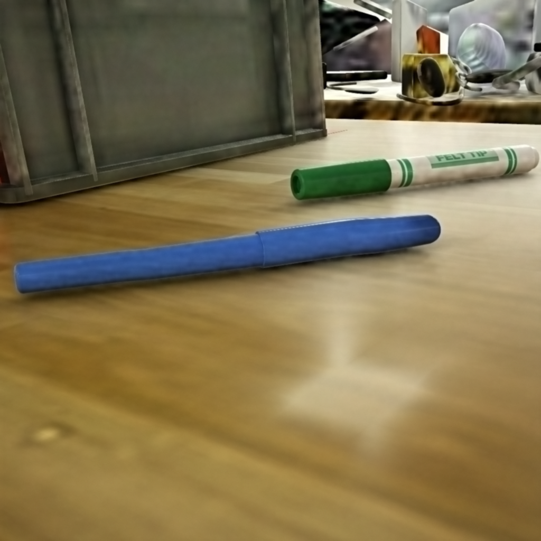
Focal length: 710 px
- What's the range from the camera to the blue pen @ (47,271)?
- 0.21 m.
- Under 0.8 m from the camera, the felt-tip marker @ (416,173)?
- Yes.
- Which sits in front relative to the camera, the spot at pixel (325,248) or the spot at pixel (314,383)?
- The spot at pixel (314,383).
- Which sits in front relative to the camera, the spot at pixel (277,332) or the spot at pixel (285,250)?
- The spot at pixel (277,332).
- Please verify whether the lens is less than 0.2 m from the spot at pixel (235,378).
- Yes.
